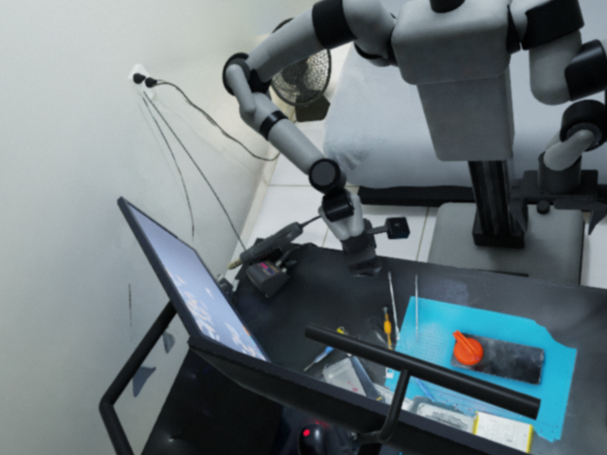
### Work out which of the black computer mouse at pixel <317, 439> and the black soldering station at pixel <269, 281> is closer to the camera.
The black computer mouse

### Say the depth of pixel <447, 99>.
104.7 centimetres

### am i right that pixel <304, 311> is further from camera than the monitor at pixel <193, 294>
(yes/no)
Yes

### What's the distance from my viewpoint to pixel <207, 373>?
125.8 centimetres

